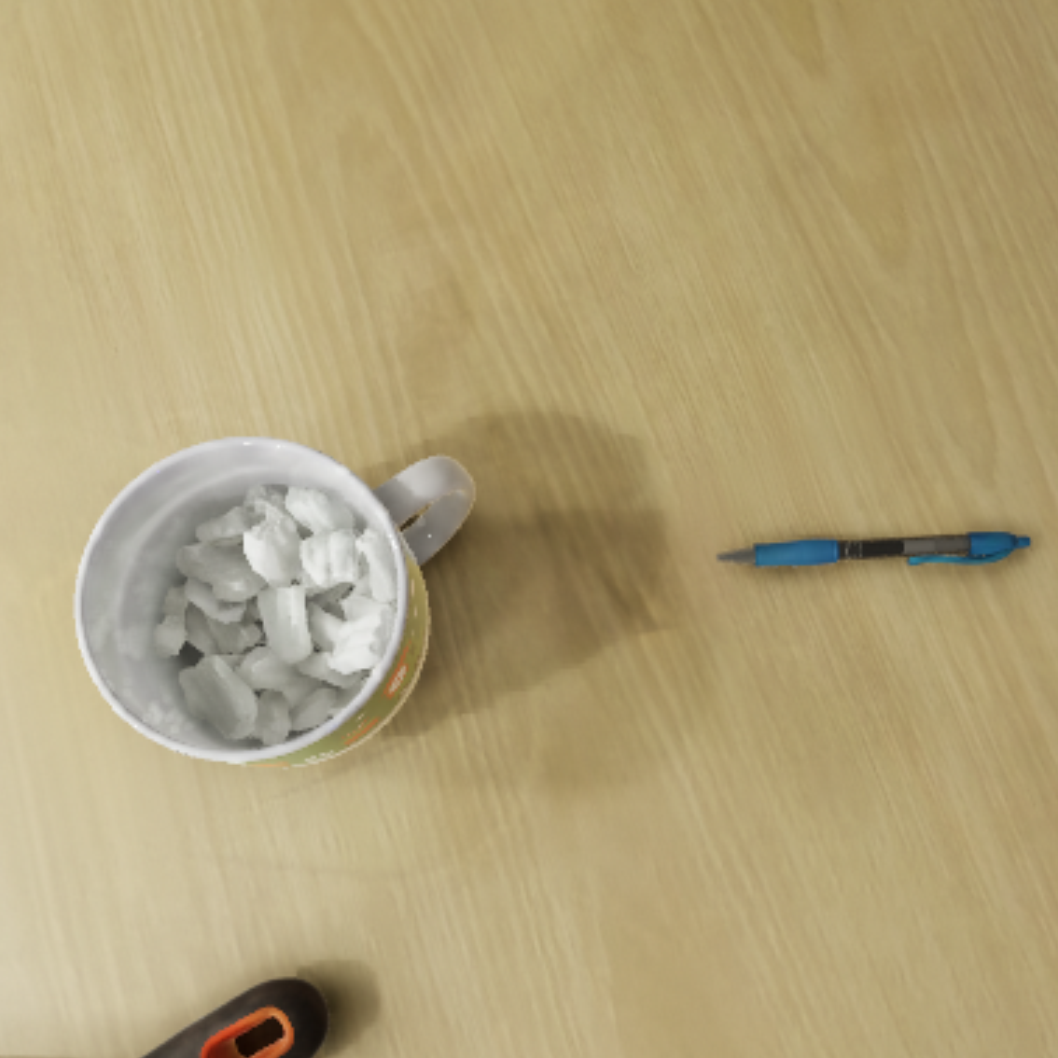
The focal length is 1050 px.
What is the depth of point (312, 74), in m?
0.507
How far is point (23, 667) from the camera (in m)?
0.459
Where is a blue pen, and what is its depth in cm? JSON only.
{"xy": [905, 547], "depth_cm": 46.2}
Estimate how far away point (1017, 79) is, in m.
0.512
